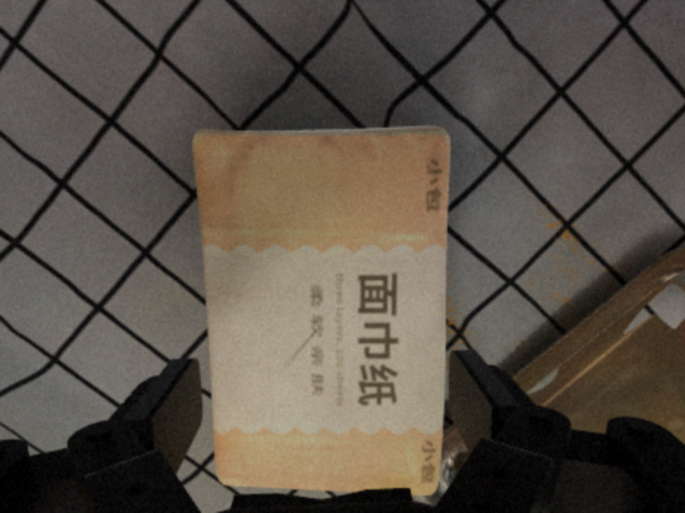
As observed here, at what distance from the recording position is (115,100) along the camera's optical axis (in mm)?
215

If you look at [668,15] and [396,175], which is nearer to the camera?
[396,175]

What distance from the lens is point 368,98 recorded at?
21.5cm

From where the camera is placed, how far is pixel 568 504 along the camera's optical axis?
9.9 centimetres

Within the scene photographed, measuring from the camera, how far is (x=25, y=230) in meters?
0.230

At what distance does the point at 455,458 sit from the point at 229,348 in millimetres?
154

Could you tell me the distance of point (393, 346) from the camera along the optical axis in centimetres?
17.9

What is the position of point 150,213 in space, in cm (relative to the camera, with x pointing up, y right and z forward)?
(2.1, -9.1, 22.9)

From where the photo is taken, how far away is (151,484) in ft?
0.256

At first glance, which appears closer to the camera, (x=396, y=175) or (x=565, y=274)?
(x=396, y=175)

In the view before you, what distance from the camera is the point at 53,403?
0.833ft

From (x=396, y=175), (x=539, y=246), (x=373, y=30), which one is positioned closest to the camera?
(x=396, y=175)

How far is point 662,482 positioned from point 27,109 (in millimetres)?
259

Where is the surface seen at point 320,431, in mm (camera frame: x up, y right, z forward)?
(-67, -8, 185)

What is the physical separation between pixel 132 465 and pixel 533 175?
0.668 ft

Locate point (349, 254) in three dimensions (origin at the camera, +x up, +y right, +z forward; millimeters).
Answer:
(1, 3, 172)

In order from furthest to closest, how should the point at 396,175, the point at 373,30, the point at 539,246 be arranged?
the point at 539,246 → the point at 373,30 → the point at 396,175

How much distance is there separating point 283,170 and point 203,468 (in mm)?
184

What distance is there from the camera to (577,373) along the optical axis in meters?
0.252

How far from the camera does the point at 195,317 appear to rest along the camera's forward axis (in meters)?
0.242

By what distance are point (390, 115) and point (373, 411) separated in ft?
0.419

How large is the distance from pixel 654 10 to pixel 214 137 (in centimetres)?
19.6

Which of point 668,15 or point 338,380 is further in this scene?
point 668,15
